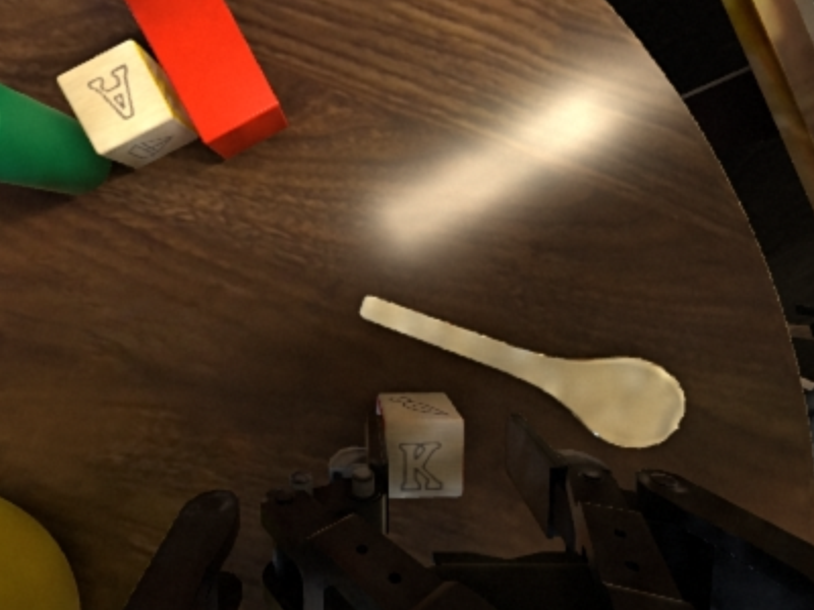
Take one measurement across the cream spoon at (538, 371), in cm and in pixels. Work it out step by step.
Physical size ≈ 14.5 cm
Endpoints: (360, 312), (679, 418)
Size in the image = √((679 - 360)² + (418 - 312)²) = 336 px
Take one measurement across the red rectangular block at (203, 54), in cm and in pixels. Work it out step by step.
Physical size ≈ 2.9 cm
Endpoints: (167, 75), (241, 34)
Size in the image = √((241 - 167)² + (75 - 34)²) = 85 px
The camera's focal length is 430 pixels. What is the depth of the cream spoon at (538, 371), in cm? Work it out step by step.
Distance from the camera = focal length × physical size / size in the image = 430 × 14.5 / 336 = 18.6 cm
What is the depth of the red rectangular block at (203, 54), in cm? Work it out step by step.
Distance from the camera = focal length × physical size / size in the image = 430 × 2.9 / 85 = 14.7 cm
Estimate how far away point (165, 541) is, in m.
0.090
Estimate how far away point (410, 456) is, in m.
0.158
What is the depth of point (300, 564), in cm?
9.0
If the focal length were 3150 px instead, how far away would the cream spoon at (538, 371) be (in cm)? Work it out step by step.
Distance from the camera = focal length × physical size / size in the image = 3150 × 14.5 / 336 = 135.9 cm
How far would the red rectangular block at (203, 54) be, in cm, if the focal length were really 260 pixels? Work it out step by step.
Distance from the camera = focal length × physical size / size in the image = 260 × 2.9 / 85 = 8.9 cm
